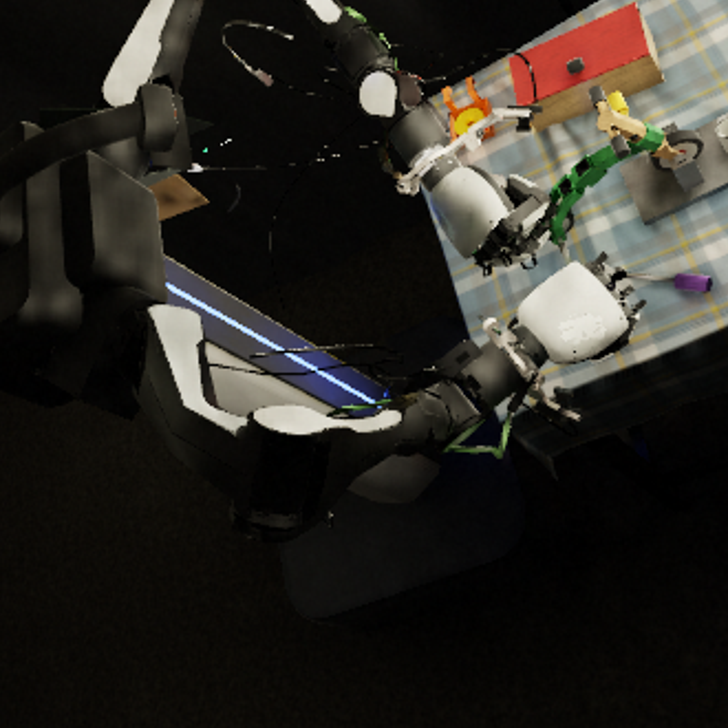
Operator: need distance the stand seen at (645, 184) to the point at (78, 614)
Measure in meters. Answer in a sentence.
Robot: The segment joining the stand seen at (645, 184) and the point at (78, 614) has a length of 1.87 m.
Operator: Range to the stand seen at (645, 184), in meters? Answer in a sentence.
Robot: The camera sees the stand seen at (645, 184) at a depth of 1.16 m.
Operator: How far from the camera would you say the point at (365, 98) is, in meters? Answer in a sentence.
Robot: Looking through the camera, the point at (365, 98) is about 1.09 m away.
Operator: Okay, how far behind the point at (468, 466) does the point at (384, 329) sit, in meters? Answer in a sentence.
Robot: The distance from the camera to the point at (384, 329) exceeds that to the point at (468, 466) by 0.48 m.
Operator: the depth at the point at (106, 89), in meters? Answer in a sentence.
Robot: From where the picture was taken, the point at (106, 89) is about 1.10 m away.
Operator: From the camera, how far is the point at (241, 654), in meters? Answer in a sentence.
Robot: Seen from the camera, the point at (241, 654) lies at a depth of 2.14 m.
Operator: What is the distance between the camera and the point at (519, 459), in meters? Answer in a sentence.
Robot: The photo places the point at (519, 459) at a depth of 1.72 m.
